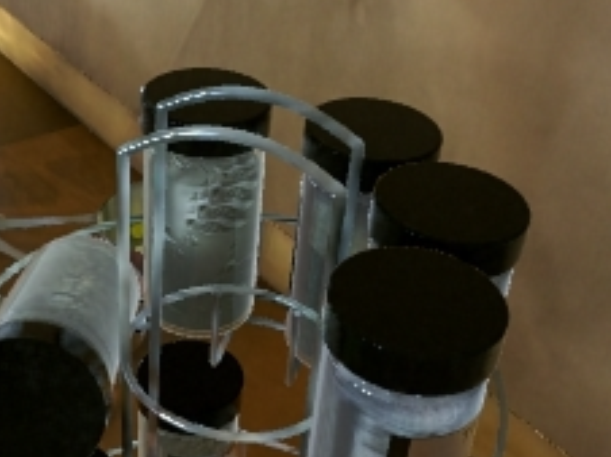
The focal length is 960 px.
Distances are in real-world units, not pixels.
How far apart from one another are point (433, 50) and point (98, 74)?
1.138ft

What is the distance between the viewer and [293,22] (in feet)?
1.75

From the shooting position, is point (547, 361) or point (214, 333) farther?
point (547, 361)

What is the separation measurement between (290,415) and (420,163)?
0.27m

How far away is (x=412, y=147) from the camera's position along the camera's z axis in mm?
305

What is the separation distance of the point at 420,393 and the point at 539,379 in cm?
25.3

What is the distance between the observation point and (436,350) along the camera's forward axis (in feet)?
0.74

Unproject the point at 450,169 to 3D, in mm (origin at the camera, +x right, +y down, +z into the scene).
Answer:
(43, -18, 295)

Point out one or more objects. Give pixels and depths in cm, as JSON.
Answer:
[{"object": "spice jar", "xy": [377, 396], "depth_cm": 23.3}]

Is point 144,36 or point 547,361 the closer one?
point 547,361

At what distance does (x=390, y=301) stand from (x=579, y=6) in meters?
0.21

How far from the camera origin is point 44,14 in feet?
2.54

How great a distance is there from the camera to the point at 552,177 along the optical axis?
0.43 metres

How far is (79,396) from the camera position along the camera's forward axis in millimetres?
260

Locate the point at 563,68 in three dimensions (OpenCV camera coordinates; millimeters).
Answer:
(106, -66, 409)

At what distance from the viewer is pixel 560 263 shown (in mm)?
437

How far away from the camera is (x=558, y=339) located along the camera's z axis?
1.475ft

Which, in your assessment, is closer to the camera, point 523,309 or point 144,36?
point 523,309
